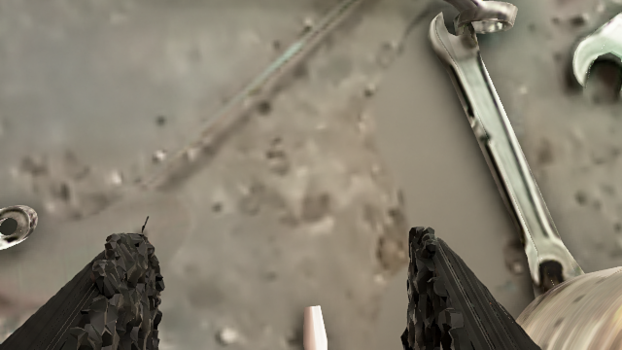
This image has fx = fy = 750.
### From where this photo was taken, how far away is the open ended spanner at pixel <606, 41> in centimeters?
about 33.9 cm

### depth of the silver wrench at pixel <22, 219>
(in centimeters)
about 32.2 cm

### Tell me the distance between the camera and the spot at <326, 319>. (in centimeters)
about 32.7 cm

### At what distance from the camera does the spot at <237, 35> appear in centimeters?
about 34.9 cm

